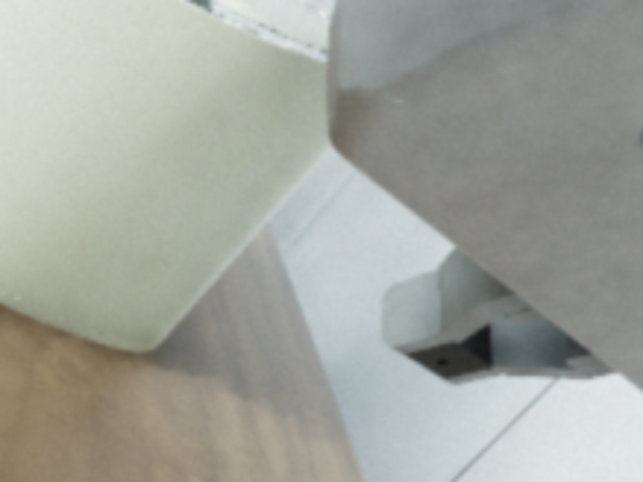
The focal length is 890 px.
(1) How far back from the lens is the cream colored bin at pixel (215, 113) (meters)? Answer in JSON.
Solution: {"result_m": 0.310}
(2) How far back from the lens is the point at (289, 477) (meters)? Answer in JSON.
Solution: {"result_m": 0.372}
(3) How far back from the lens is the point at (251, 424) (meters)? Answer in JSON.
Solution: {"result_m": 0.387}
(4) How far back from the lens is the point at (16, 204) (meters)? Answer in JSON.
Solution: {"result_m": 0.301}
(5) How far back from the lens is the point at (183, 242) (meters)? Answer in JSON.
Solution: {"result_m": 0.335}
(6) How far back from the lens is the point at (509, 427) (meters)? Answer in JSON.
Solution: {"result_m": 0.523}
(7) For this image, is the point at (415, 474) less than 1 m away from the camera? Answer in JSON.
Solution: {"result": true}
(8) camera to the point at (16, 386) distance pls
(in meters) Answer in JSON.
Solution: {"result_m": 0.280}
